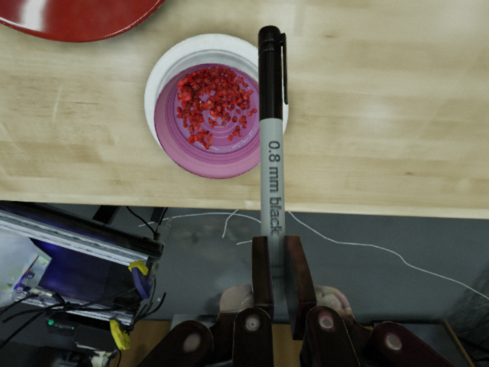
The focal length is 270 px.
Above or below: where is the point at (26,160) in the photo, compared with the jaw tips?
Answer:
above
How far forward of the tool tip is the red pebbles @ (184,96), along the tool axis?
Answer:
18.1 cm
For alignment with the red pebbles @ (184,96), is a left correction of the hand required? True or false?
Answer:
true
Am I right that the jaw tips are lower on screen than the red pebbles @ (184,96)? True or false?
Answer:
true
